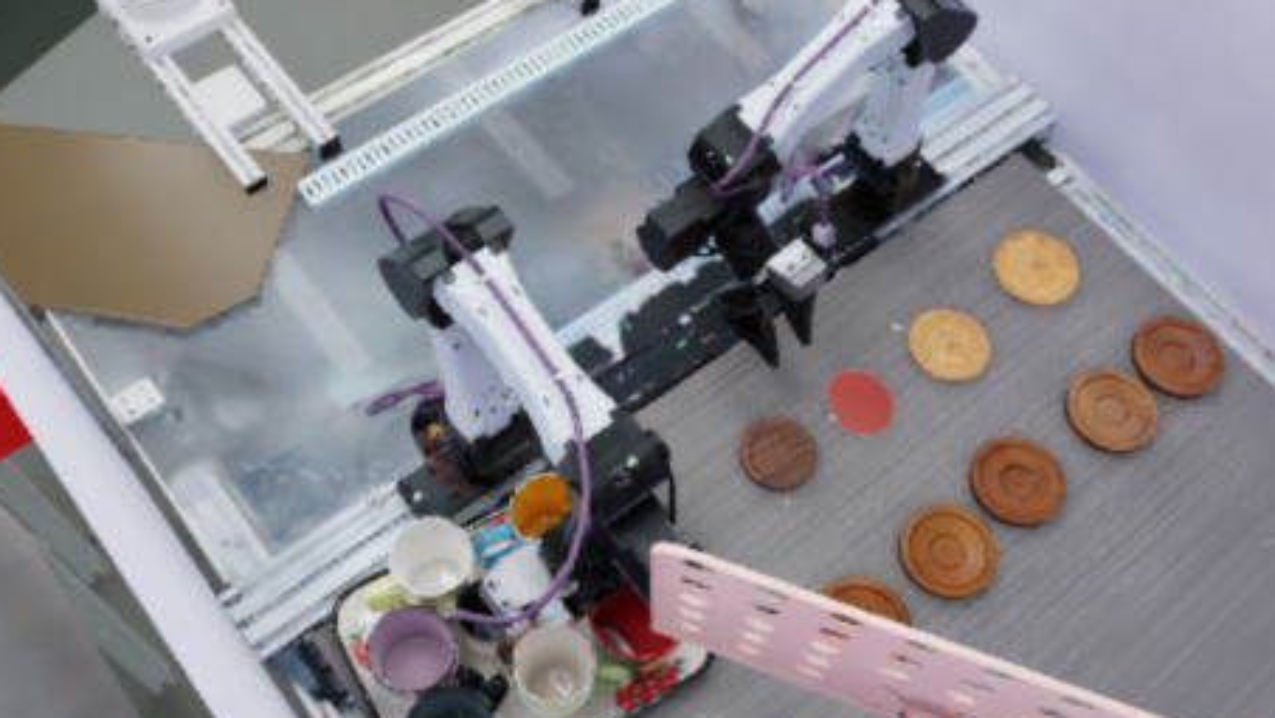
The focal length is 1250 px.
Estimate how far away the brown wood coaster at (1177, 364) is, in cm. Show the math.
True size ≈ 11.1 cm
Opposite edges: (1143, 324), (1209, 390)
Size in the image = √((1209 - 1143)² + (390 - 324)²) = 93 px
Depth = focal length × true size / size in the image = 1250 × 11.1 / 93 = 149.2 cm
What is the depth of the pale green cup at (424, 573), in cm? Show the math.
True size ≈ 8.1 cm
Opposite edges: (388, 552), (458, 594)
Size in the image = √((458 - 388)² + (594 - 552)²) = 82 px
Depth = focal length × true size / size in the image = 1250 × 8.1 / 82 = 123.5 cm
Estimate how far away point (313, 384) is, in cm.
146.3
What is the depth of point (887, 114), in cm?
138.8
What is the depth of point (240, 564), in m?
1.360
